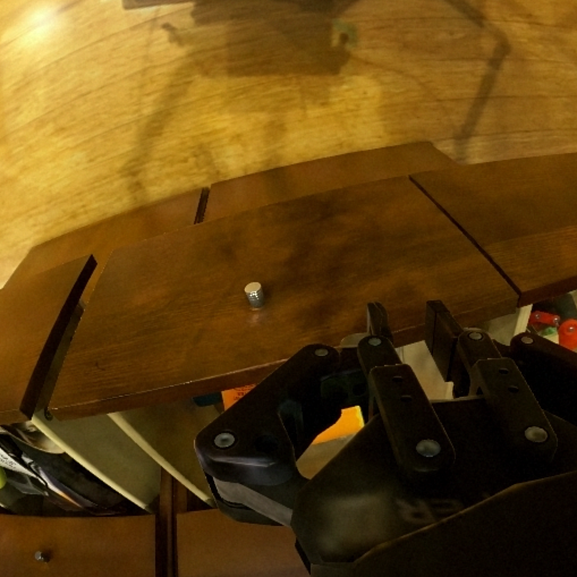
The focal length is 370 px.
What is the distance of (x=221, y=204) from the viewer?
97.3 centimetres

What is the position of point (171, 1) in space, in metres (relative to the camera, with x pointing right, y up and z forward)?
(-0.344, 0.773, 0.778)

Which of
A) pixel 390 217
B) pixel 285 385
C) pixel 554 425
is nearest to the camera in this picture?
pixel 554 425

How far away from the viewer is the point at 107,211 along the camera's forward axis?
113.5 cm

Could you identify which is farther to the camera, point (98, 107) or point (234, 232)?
point (98, 107)

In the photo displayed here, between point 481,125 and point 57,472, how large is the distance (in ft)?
4.619

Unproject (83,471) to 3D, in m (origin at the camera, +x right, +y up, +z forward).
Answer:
(-0.268, -0.227, 0.390)

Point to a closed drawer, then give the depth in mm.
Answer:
(32, 553), 329 mm

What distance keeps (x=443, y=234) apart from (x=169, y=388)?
0.793 ft

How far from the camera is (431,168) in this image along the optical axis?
917 millimetres

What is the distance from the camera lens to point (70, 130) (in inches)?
37.57

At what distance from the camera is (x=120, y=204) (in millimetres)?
1129

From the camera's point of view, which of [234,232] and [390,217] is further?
[234,232]

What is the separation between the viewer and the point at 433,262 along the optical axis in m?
0.264

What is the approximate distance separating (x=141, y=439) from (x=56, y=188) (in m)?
1.096

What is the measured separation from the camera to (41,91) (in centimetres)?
85.9

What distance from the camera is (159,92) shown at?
93.5 cm

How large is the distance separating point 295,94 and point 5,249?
1.188 m
